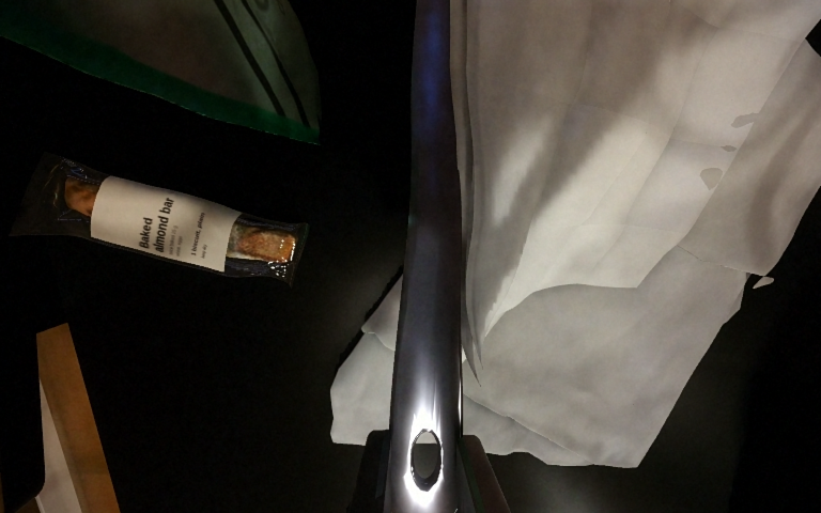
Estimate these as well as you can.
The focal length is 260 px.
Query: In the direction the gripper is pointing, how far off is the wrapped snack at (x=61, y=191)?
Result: 6 cm
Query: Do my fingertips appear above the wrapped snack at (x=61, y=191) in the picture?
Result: no
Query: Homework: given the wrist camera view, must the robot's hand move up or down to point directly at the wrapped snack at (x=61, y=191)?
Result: up
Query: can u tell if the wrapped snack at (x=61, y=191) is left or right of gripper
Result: left
